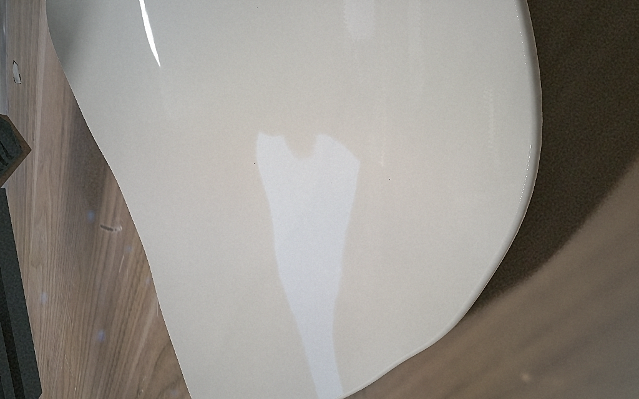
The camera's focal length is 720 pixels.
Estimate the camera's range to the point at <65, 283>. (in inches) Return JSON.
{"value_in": 20.2}
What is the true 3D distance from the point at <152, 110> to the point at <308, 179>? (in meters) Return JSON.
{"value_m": 0.102}
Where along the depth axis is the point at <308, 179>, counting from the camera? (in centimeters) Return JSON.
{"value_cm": 19.7}
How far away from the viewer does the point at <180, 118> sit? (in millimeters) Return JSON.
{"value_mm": 258}
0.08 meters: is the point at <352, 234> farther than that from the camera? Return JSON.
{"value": true}
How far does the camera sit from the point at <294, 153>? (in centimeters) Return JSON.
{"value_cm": 20.1}
